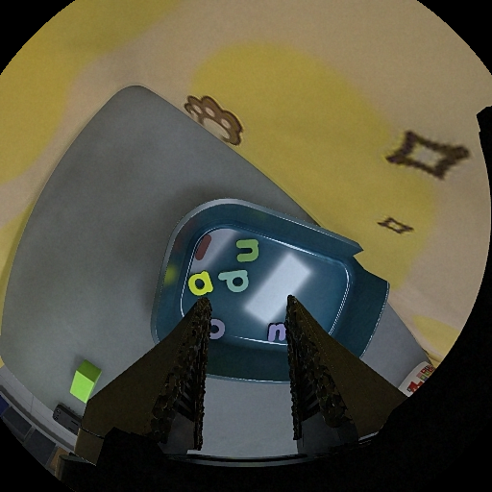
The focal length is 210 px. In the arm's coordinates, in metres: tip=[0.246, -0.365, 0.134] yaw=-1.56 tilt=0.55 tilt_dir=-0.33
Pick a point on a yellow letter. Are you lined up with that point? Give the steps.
Yellow letter: at (206, 278)
Where the gripper would land: (223, 265)
Error right in the picture ≈ -0.020 m
Error up in the picture ≈ -0.013 m
Picture right, in the arm's axes = (cos(yaw), sin(yaw)) = (cos(-1.56), sin(-1.56)) = (0.011, -1.000)
Picture up, in the arm's axes = (-sin(yaw), cos(yaw)) = (1.000, 0.011)
Move = error right * picture right + error up * picture up = -0.020 * (0.011, -1.000) + (-0.013) * (1.000, 0.011) = (-0.013, 0.020) m
Target = tip + move = (0.246, -0.365) + (-0.013, 0.020) = (0.233, -0.345) m
Length of the move = sqrt((-0.013)^2 + 0.020^2) = 0.024 m
Lined up (within 0.02 m)? 0.024 >= 0.02, so no
